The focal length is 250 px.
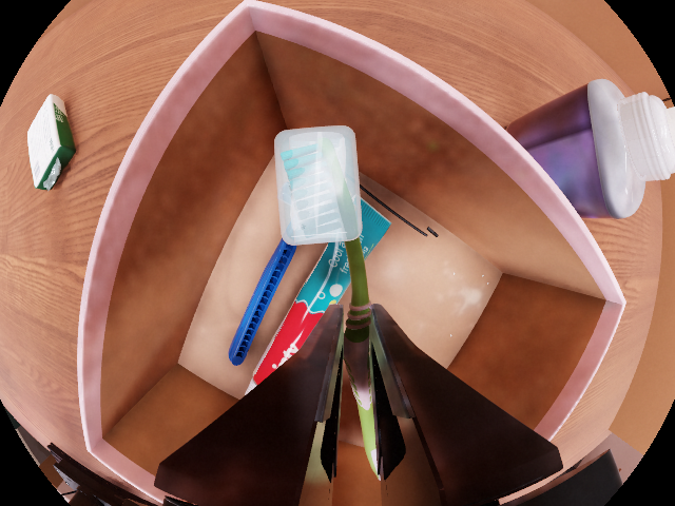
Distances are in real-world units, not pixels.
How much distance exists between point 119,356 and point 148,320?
0.021m

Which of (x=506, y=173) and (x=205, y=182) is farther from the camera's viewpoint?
(x=205, y=182)

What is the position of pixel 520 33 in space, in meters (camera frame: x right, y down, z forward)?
(0.197, -0.237, 0.146)

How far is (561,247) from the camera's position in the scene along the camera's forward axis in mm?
71

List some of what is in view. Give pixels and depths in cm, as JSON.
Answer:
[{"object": "blue razor", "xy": [268, 289], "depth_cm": 13.9}]

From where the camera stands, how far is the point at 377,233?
144 mm

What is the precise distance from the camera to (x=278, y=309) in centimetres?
15.0

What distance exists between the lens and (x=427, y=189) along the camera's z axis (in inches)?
4.38

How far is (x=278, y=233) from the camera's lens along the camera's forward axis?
0.145m

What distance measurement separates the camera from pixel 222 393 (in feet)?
0.488

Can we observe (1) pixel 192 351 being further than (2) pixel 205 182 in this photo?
Yes

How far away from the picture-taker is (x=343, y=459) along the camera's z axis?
0.143 m

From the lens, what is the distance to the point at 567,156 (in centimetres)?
8.9

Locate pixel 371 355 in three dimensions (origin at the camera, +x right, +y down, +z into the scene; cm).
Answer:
(1.2, 3.6, 8.4)

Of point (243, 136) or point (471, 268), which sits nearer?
point (243, 136)

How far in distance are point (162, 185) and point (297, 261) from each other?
0.313 feet

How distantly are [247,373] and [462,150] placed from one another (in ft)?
0.569

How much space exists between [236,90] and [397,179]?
0.087 metres
